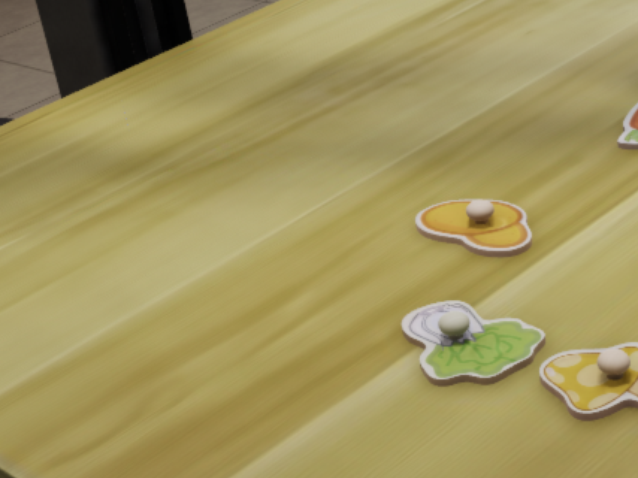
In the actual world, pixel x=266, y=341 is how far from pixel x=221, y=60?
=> 404 millimeters
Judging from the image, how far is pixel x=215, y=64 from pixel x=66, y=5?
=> 329 millimeters
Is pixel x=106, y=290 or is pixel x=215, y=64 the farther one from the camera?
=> pixel x=215, y=64
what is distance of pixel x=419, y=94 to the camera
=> 860 millimeters
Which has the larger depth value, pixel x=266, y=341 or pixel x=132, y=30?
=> pixel x=132, y=30
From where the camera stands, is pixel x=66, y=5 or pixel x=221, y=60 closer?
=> pixel x=221, y=60
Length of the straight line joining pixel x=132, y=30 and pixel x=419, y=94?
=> 476 millimeters
